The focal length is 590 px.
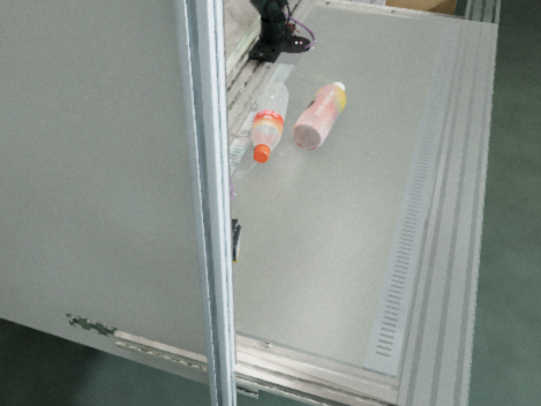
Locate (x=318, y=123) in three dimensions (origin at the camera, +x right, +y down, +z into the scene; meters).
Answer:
(0.094, -0.156, 1.172)

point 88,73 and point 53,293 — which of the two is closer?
point 88,73

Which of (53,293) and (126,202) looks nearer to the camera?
(126,202)

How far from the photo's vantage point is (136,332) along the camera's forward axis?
87.3 centimetres

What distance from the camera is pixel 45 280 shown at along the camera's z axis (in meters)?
0.859

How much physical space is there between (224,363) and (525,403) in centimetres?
121.1

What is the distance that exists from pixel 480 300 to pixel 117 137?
62.90 inches

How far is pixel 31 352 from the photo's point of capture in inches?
68.33

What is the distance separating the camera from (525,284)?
198.2 centimetres

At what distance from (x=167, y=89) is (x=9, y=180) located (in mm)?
298

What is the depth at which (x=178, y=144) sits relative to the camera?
596mm

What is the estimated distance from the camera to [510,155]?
248.8 cm

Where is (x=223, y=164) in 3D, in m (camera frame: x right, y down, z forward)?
(-0.047, -0.038, 0.579)

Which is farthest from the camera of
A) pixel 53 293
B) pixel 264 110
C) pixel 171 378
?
pixel 171 378

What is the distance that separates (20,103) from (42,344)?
4.331 feet

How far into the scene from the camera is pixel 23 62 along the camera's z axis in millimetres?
587

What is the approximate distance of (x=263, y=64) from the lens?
57.82 inches
